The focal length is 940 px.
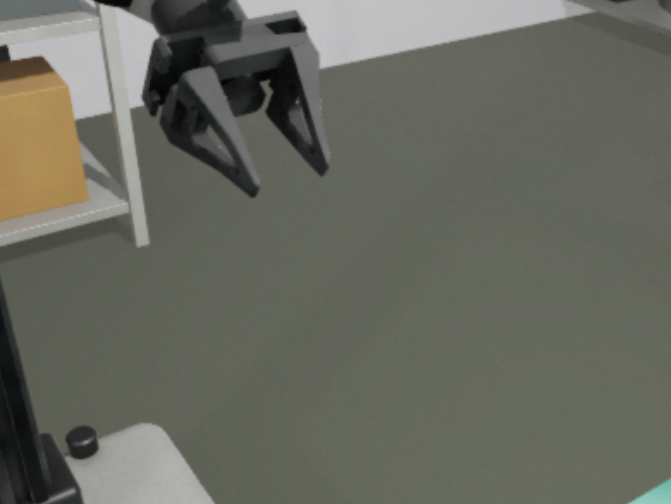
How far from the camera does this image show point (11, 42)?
6.182ft

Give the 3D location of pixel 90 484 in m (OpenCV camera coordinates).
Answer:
(-0.320, 0.305, 1.272)

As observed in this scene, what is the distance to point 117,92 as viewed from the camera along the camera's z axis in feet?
6.627

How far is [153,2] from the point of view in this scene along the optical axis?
0.621 meters

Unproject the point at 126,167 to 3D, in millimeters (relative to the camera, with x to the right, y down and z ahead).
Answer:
(-452, -184, 2106)

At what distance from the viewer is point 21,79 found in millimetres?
2063

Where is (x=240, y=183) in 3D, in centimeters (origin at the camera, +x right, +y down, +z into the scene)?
(-5.8, -4.2, 58.9)

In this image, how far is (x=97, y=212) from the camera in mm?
2134

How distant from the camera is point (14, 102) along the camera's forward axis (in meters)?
1.997

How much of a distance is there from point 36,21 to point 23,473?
3.627 feet

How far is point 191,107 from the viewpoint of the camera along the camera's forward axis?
1.903ft

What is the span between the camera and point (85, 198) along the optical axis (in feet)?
7.104

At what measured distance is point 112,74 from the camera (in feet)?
6.555
